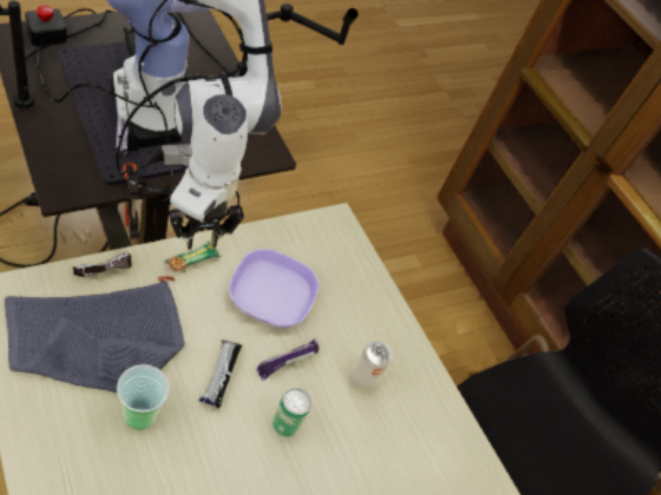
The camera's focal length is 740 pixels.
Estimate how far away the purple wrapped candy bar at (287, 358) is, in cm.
154.6
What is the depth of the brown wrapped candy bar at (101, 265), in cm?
155.5
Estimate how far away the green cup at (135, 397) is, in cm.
138.6
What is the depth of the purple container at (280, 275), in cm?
162.3
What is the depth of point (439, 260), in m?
2.70
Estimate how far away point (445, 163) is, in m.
3.03
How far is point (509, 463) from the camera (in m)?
1.77
